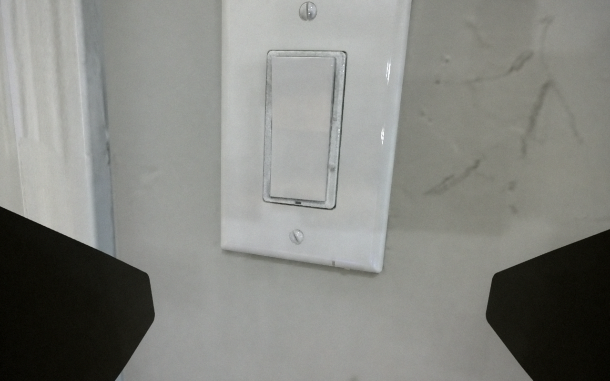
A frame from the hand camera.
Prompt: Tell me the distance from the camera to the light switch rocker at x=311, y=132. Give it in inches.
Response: Approximately 6 inches

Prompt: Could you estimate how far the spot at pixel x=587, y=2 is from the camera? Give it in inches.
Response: Approximately 5 inches

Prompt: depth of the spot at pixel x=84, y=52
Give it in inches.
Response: Approximately 6 inches

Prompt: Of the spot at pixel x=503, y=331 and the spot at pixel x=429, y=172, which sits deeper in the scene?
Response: The spot at pixel x=429, y=172

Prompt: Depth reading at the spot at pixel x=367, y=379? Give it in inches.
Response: Approximately 7 inches

